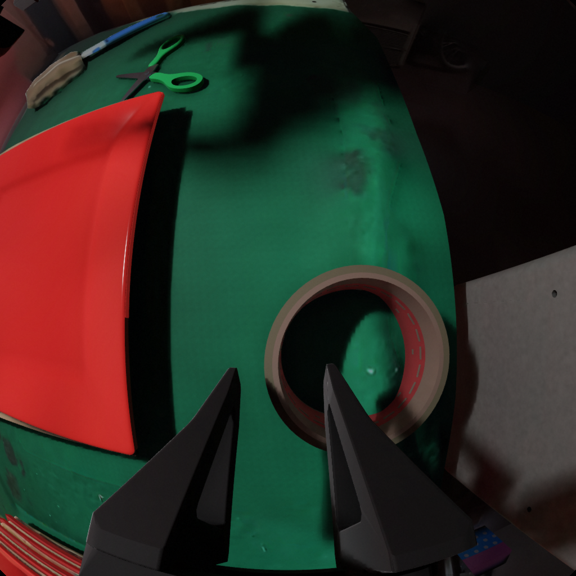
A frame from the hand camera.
Of pixel <462, 473> and pixel <225, 412>, the camera is closer to pixel <225, 412>.
Of pixel <14, 208> and pixel <200, 472>, the camera is closer to pixel <200, 472>.
Of the green handled scissors at <190, 76> and pixel <329, 409>, the camera is closer to pixel <329, 409>.
Of pixel <550, 418> and pixel <460, 389>, the camera is closer to pixel <550, 418>.
Looking through the camera, the brush at <70, 62> is about 18.9 cm away.
